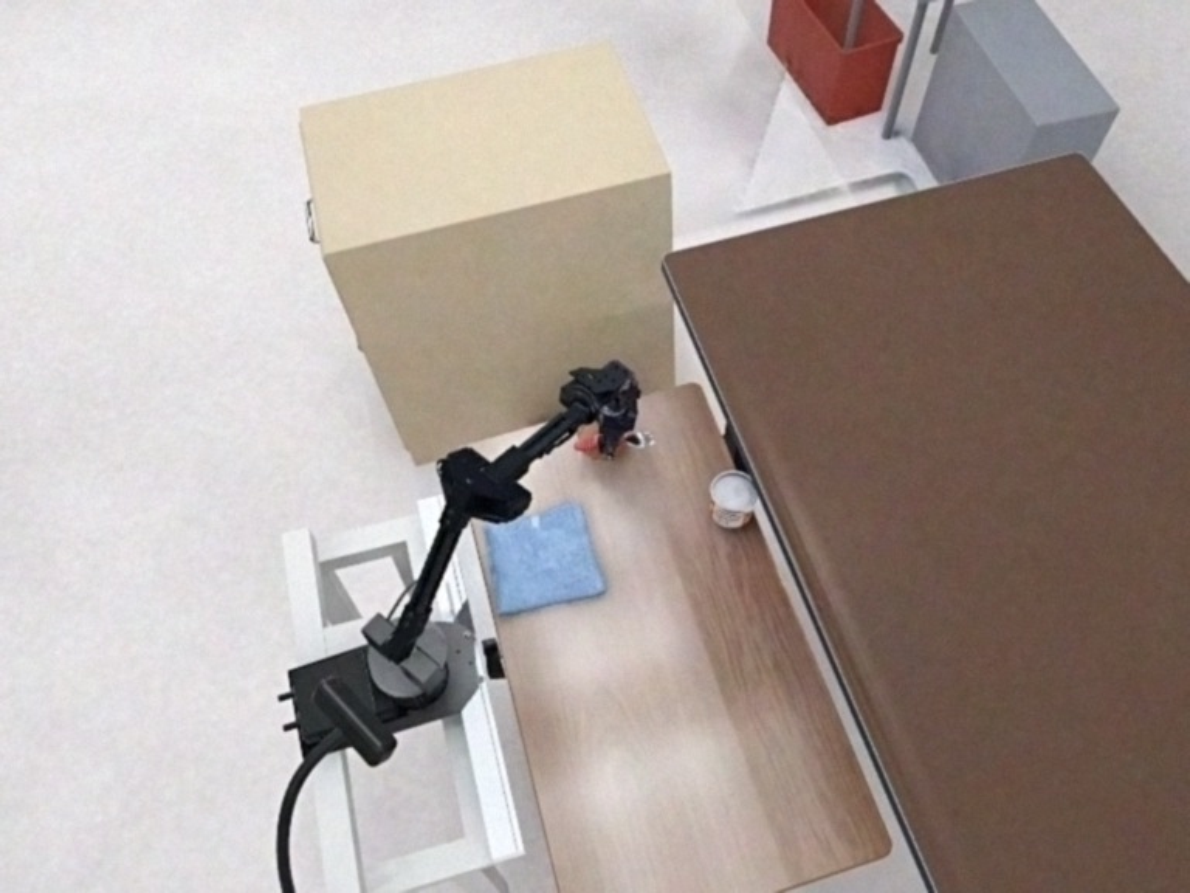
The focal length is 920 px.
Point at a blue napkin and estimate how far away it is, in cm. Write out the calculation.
Position in the image: (536, 563)
Edges: (489, 569), (591, 547)
Span in pixels = √((591 − 489)² + (569 − 547)²) = 104 px
Physical span ≈ 14.9 cm
Depth = focal length × physical span / span in pixels = 920 × 14.9 / 104 = 131.8 cm
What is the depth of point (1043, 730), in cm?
106.5
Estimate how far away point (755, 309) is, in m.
1.402
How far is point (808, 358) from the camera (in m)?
1.350
